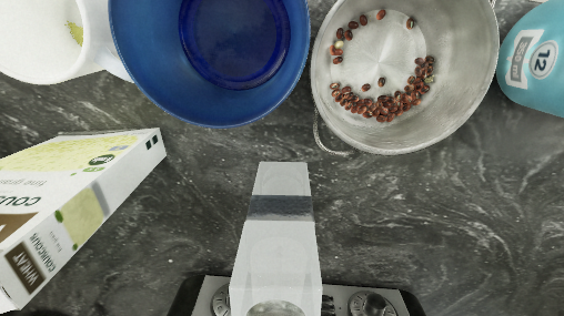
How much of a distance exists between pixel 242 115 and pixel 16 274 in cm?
12.3

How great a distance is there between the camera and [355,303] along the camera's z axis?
0.29 meters

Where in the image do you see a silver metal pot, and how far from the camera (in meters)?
[463,60], 0.207 meters

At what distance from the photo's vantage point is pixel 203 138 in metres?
0.27

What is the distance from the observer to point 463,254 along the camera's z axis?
1.032 feet

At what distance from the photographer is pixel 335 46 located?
224 millimetres

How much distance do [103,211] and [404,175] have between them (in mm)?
255

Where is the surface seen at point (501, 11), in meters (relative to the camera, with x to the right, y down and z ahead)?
(0.172, -0.115, 0.217)

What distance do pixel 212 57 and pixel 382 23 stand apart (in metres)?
0.14

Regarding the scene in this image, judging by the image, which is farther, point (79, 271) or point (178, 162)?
point (79, 271)

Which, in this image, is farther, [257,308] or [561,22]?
[561,22]

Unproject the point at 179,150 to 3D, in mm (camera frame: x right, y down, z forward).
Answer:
(-98, -7, 272)

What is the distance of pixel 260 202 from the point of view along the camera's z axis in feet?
0.68

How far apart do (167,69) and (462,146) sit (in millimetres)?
261

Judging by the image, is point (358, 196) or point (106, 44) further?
point (358, 196)

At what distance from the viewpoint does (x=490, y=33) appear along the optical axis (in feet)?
0.57

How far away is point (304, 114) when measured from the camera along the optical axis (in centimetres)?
25.5

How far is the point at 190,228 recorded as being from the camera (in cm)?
30.9
